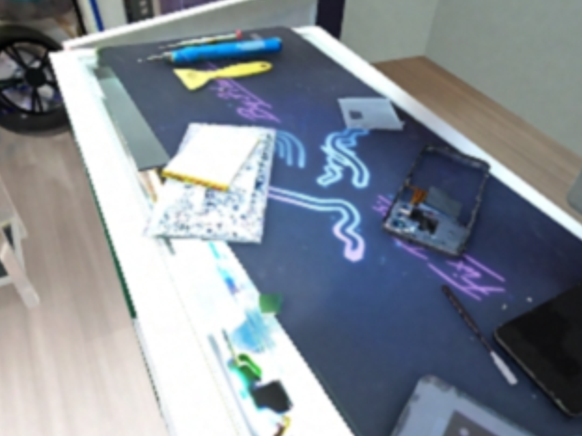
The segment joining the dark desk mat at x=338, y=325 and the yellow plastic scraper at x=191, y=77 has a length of 397 mm.
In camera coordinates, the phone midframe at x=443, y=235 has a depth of 398 mm.
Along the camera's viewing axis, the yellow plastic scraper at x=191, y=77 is 586 mm out.
